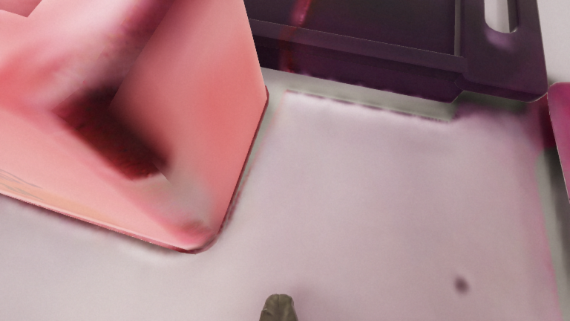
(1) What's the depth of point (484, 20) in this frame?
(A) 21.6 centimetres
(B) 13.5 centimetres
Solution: (B) 13.5 centimetres
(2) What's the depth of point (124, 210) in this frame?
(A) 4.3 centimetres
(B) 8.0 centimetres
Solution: (B) 8.0 centimetres
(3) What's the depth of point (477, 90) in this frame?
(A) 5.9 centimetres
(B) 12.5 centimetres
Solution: (B) 12.5 centimetres
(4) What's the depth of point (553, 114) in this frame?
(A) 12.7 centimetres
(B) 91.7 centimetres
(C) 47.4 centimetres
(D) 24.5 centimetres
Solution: (A) 12.7 centimetres
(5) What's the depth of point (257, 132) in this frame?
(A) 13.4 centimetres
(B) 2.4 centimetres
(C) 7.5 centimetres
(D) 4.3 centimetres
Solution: (A) 13.4 centimetres
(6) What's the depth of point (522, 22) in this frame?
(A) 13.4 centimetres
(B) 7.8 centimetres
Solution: (A) 13.4 centimetres
